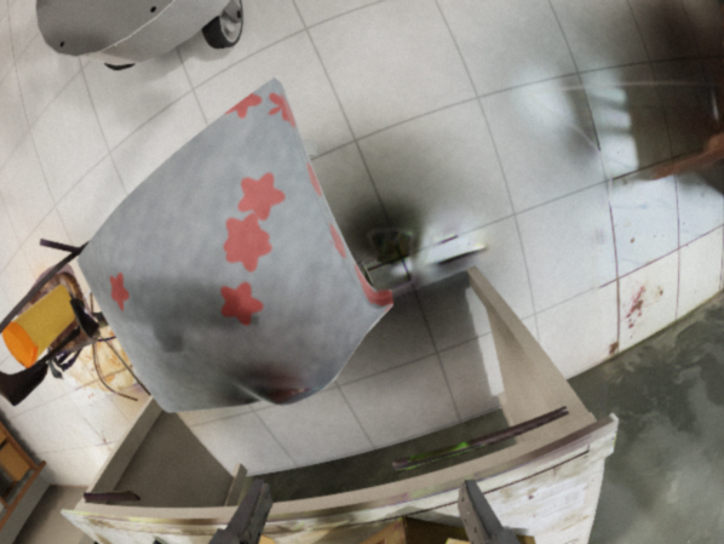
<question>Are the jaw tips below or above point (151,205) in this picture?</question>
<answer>Below</answer>
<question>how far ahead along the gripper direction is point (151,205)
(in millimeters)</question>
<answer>247 mm</answer>
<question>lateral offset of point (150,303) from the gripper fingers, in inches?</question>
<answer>Left by 10.6 in</answer>
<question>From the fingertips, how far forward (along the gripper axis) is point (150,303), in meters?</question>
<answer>0.245 m</answer>
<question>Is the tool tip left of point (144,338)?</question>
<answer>No</answer>
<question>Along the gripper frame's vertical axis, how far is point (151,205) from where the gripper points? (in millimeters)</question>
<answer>Up by 175 mm</answer>
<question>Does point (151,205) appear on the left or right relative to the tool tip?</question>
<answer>Left</answer>
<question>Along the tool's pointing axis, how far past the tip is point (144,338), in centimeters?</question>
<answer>25.7 cm</answer>
